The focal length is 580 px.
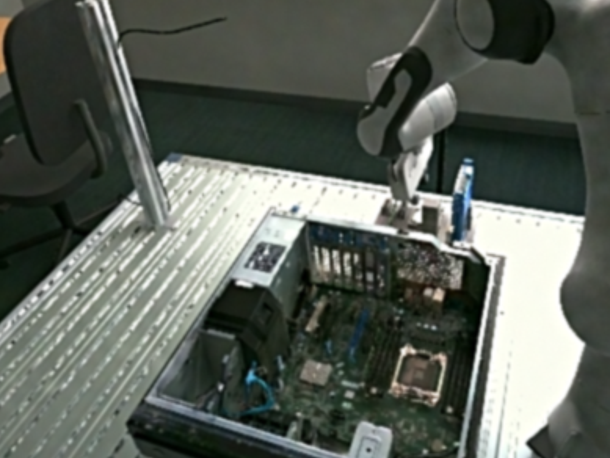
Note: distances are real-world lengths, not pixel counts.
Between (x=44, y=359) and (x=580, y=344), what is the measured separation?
3.058ft

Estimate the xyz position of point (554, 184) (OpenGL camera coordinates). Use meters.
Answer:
(1.150, 0.209, -2.638)

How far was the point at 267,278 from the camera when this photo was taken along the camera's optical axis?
0.919 meters

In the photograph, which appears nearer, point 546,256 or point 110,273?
point 546,256

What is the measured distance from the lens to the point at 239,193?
54.66 inches

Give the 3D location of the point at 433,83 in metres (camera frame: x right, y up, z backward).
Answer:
(0.183, 0.207, -0.806)

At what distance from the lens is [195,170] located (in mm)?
1483

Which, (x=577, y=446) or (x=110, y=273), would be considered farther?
(x=110, y=273)

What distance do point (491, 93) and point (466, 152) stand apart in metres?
0.349

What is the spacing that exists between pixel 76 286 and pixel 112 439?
1.249 ft

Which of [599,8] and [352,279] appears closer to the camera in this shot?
[599,8]

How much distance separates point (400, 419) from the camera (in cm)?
87.7

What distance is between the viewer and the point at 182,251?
1246 millimetres

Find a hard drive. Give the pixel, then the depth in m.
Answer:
(458,209), 1.071 m

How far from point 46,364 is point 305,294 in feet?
1.556

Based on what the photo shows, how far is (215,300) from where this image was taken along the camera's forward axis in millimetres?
892

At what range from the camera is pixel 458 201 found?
106.0 centimetres

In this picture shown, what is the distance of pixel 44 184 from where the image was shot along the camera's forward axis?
2139 millimetres
